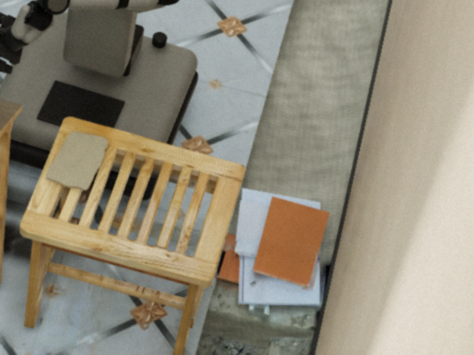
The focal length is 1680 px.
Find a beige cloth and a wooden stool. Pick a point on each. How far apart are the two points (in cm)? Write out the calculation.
Beige cloth: at (82, 157), depth ≈ 407.9 cm
Wooden stool: at (192, 275), depth ≈ 390.6 cm
Gap in the image plane ≈ 38.5 cm
Depth gap = 407.9 − 390.6 = 17.3 cm
Straight-line distance = √(gap in the image plane² + depth gap²) = √(38.5² + 17.3²) = 42.2 cm
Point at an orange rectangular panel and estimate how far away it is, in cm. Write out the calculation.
Location: (298, 236)
Edge pixels: (261, 234), (318, 250)
Size in pixels = √((318 − 261)² + (250 − 234)²) = 59 px
True size ≈ 15.8 cm
Distance from the camera = focal length × true size ÷ size in pixels = 1680 × 15.8 ÷ 59 = 449.9 cm
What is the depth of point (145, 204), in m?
4.524
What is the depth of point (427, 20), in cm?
339.3
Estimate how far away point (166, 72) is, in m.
4.597
